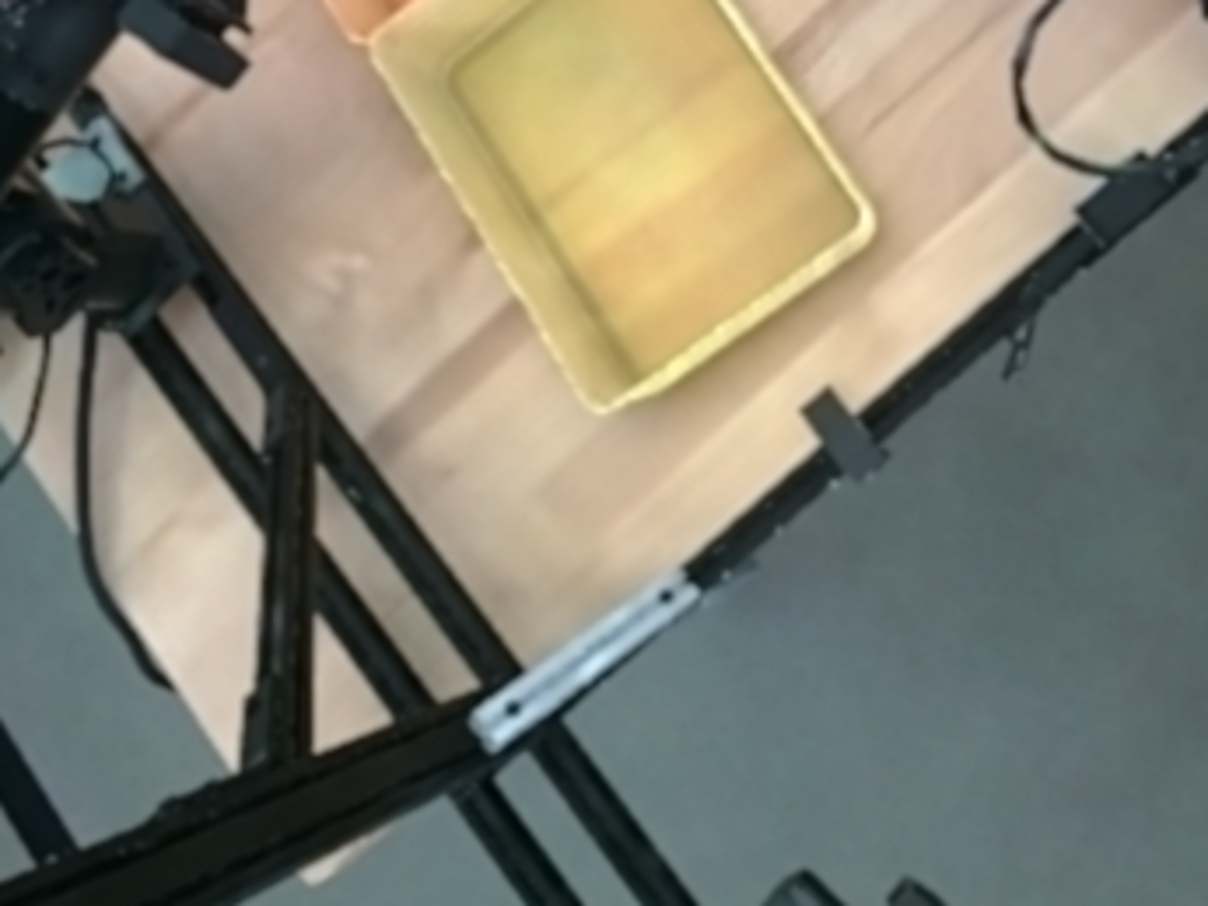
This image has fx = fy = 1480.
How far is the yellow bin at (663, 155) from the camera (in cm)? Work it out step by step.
Physical size: about 18.8 cm
Edges: (476, 227), (756, 36)
Size in pixels = sqrt((756 - 476)^2 + (227 - 36)^2) = 339 px
Distance from the camera = focal length * physical size / size in pixels = 1480 * 18.8 / 339 = 82.1 cm
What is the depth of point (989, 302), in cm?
78.5
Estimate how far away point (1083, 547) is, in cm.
158.2
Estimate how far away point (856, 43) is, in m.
0.813
